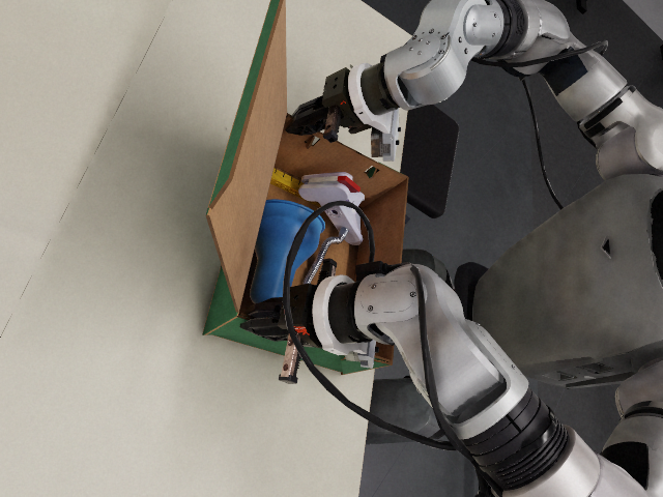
Judge whether the spot at (x=224, y=56) lies more than 30 centimeters away from the camera. Format: JSON
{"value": true}
Judge whether the spot at (x=291, y=103) lies more than 40 centimeters away from the camera. Format: JSON
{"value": true}
Judge whether the spot at (x=314, y=447) lies more than 100 centimeters away from the camera. Format: JSON
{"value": false}
Judge whether the spot at (x=86, y=21) lies more than 100 centimeters away from the camera. Format: JSON
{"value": false}
Judge whether the spot at (x=236, y=400) lies more than 20 centimeters away from the camera. Format: JSON
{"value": true}
